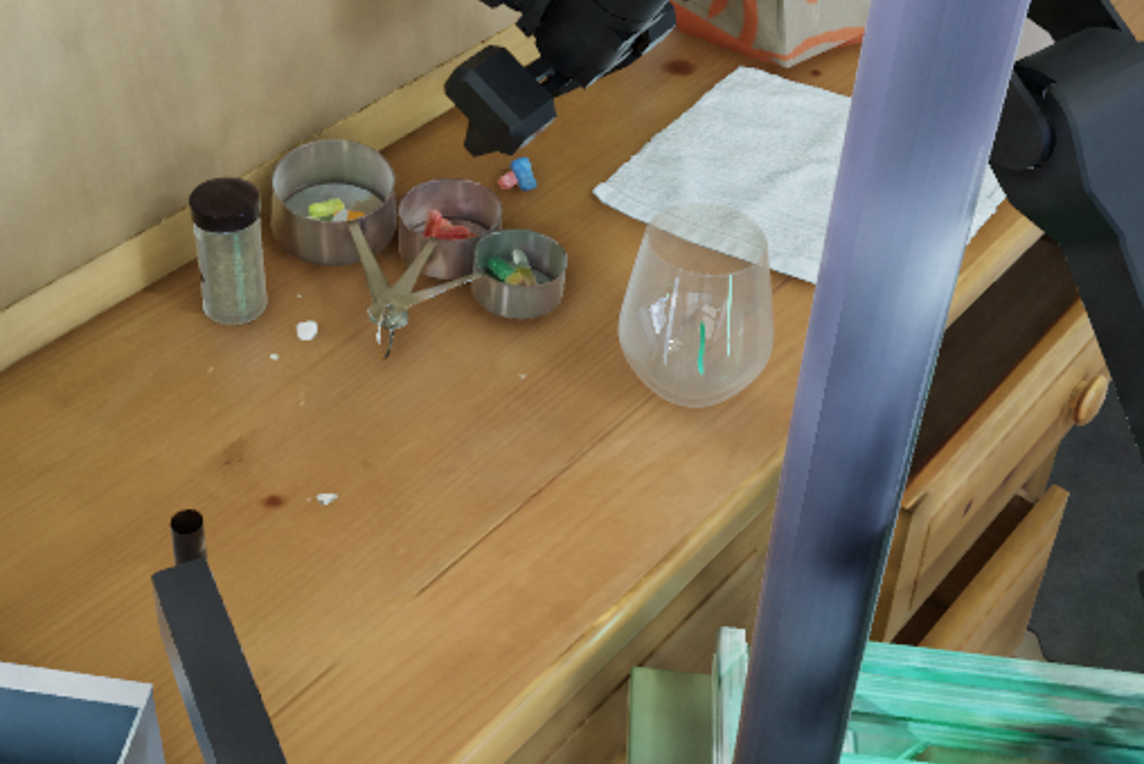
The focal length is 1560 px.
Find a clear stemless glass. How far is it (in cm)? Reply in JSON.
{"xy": [687, 294], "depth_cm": 86.9}
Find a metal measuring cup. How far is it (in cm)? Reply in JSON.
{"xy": [417, 203], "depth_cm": 107.5}
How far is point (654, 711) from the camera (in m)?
0.88
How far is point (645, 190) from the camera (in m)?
1.11
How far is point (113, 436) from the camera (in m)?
0.92
